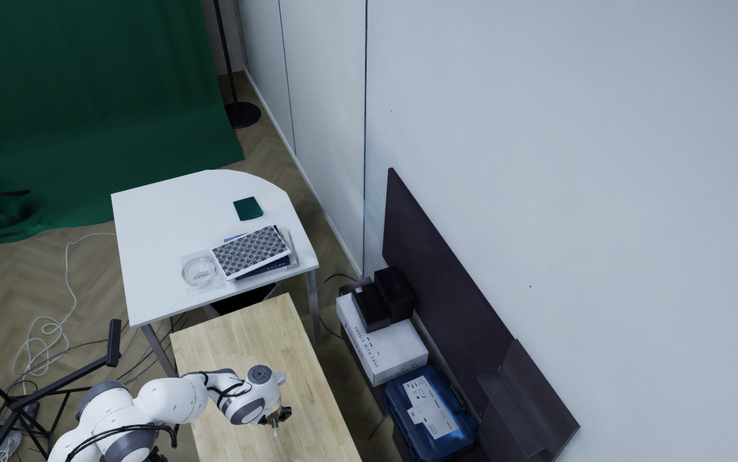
[request] Distance from camera to the white carton @ (392, 345) minus distance to the spot at pixel (280, 398): what is it? Measure in meters. Return JSON.
[reply] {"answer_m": 0.66}
[request] Depth of the blue case @ (418, 408) from the viewer? Measure in meters. Return JSON.
[reply] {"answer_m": 2.24}
[request] Could you figure out which of the spot at pixel (214, 457) and the black box @ (374, 312) is farther away? Return JSON.
[reply] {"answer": "black box @ (374, 312)"}
[request] Please report the distance between the lens and the spot at pixel (309, 257). Measure in meters. Return JSON.
[reply] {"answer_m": 2.46}
[request] What's the front-to-back distance from the spot at pixel (485, 254) to the spot at pixel (296, 359), relative to the camera? Measure in meters. Return JSON.
[reply] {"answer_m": 0.40}
[request] Check: the spot at pixel (196, 460) nearer than 1.4 metres to camera? Return JSON.
[reply] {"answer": false}
